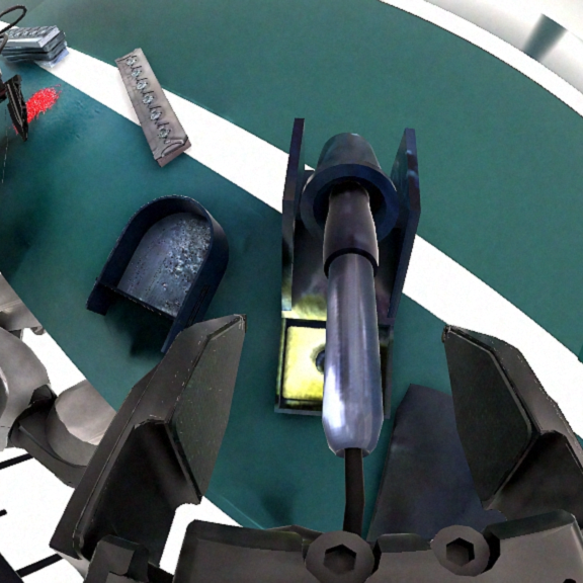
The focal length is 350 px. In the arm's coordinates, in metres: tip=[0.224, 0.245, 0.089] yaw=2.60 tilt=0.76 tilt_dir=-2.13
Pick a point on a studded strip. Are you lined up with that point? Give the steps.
Studded strip: pixel (176, 145)
Going straight down, the gripper lands at: (343, 334)
Offset right in the picture ~ -0.142 m
Offset up in the picture ~ 0.172 m
Picture right, in the arm's axes = (cos(yaw), sin(yaw)) = (cos(2.60), sin(2.60)) = (-0.857, 0.516)
Picture up, in the arm's axes = (-sin(yaw), cos(yaw)) = (-0.516, -0.857)
Move = offset right * picture right + offset up * picture up = -0.142 * (-0.857, 0.516) + 0.172 * (-0.516, -0.857) = (0.033, -0.221) m
Goal = tip + move = (0.224, 0.245) + (0.033, -0.221) = (0.257, 0.024) m
Length of the move = sqrt(0.033**2 + (-0.221)**2) = 0.223 m
Lined up (within 0.02 m)? 0.223 >= 0.02, so no
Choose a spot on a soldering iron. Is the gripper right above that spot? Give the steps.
Soldering iron: pixel (346, 220)
Going straight down, the gripper lands at: (343, 334)
Offset right in the picture ~ 0.000 m
Offset up in the picture ~ 0.046 m
Picture right, in the arm's axes = (cos(yaw), sin(yaw)) = (cos(2.60), sin(2.60)) = (-0.857, 0.516)
Picture up, in the arm's axes = (-sin(yaw), cos(yaw)) = (-0.516, -0.857)
Move = offset right * picture right + offset up * picture up = 0.000 * (-0.857, 0.516) + 0.046 * (-0.516, -0.857) = (-0.024, -0.039) m
Goal = tip + move = (0.224, 0.245) + (-0.024, -0.039) = (0.200, 0.206) m
Length of the move = sqrt((-0.024)**2 + (-0.039)**2) = 0.046 m
Lined up (within 0.02 m)? 0.046 >= 0.02, so no
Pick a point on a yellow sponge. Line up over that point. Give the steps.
Yellow sponge: pixel (303, 342)
Going straight down, the gripper lands at: (343, 334)
Offset right in the picture ~ -0.018 m
Offset up in the picture ~ 0.011 m (as if seen from straight overhead; perspective puts the point's pixel below the landing spot)
Picture right, in the arm's axes = (cos(yaw), sin(yaw)) = (cos(2.60), sin(2.60)) = (-0.857, 0.516)
Picture up, in the arm's axes = (-sin(yaw), cos(yaw)) = (-0.516, -0.857)
Move = offset right * picture right + offset up * picture up = -0.018 * (-0.857, 0.516) + 0.011 * (-0.516, -0.857) = (0.010, -0.019) m
Goal = tip + move = (0.224, 0.245) + (0.010, -0.019) = (0.234, 0.226) m
Length of the move = sqrt(0.010**2 + (-0.019)**2) = 0.021 m
Lined up already (within 0.02 m)? 0.021 >= 0.02, so no
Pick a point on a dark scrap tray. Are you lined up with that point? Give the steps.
Dark scrap tray: pixel (142, 267)
Going straight down, the gripper lands at: (343, 334)
Offset right in the picture ~ -0.150 m
Offset up in the picture ~ 0.061 m
Picture right, in the arm's axes = (cos(yaw), sin(yaw)) = (cos(2.60), sin(2.60)) = (-0.857, 0.516)
Picture up, in the arm's axes = (-sin(yaw), cos(yaw)) = (-0.516, -0.857)
Move = offset right * picture right + offset up * picture up = -0.150 * (-0.857, 0.516) + 0.061 * (-0.516, -0.857) = (0.097, -0.130) m
Goal = tip + move = (0.224, 0.245) + (0.097, -0.130) = (0.321, 0.115) m
Length of the move = sqrt(0.097**2 + (-0.130)**2) = 0.162 m
Lined up (within 0.02 m)? 0.162 >= 0.02, so no
